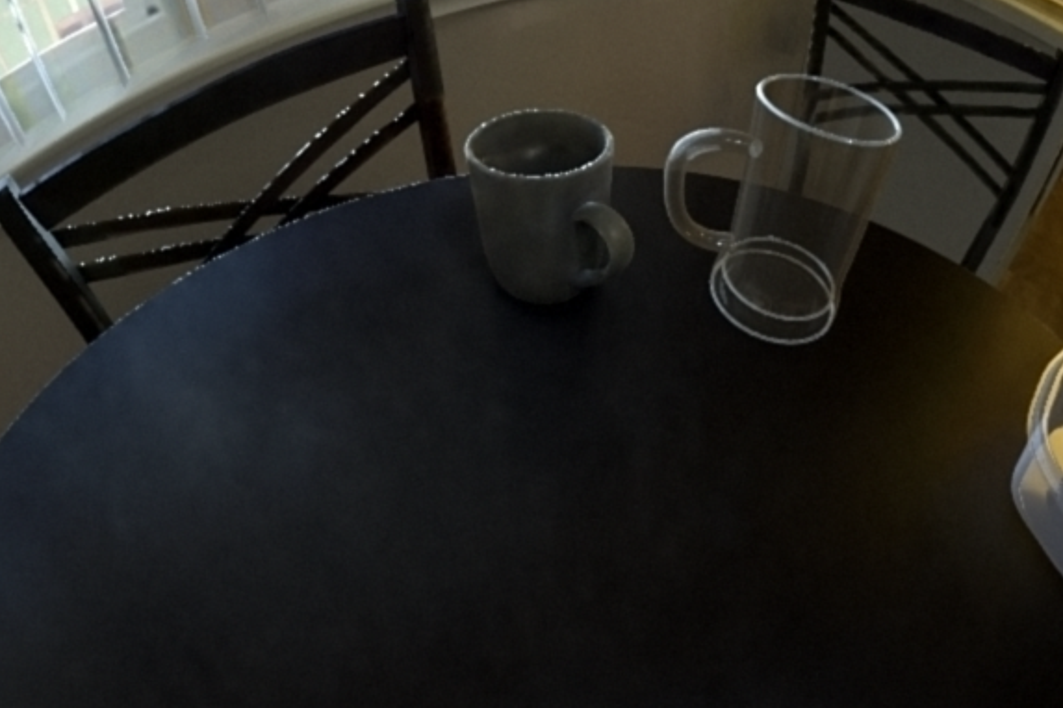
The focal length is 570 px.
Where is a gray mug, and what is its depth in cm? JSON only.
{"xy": [524, 193], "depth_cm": 30.6}
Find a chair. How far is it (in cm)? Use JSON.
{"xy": [125, 160], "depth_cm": 43.7}
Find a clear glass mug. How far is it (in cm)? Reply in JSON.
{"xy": [817, 217], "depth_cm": 27.9}
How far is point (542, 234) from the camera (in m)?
0.327
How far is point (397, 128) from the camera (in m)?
0.568
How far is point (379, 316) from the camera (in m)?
0.391
